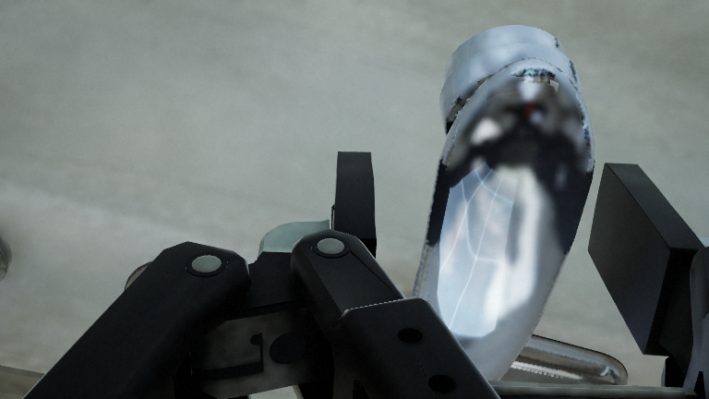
### In this image, which is closer: point [150, 248] or the faucet at [517, 193]?
Looks like the faucet at [517, 193].

### What is the distance between the camera and point [679, 179]? I need it in centimeters. Round it.
I'd estimate 49cm.

### Distance of point [390, 375] from the lens? I need it in centimeters. Round it.
Looks like 9cm.

### Guess how far point [72, 6] is from the lens. I need it in centimeters. Round it.
Around 41cm.

### At what distance from the camera does point [318, 398] appear? I need it in centimeters. Round it.
The camera is 12cm from point [318, 398].

### Determine whether point [159, 64] is positioned at a distance of less than 24cm from the camera.
nope

### What distance separates the faucet at [517, 193] from point [72, 6]? I need it in centimeters. Round it.
34cm or so.

### If I drew a straight line from point [22, 340] to point [679, 179], how long would it be? I need it in centimeters. Round it.
Roughly 38cm.

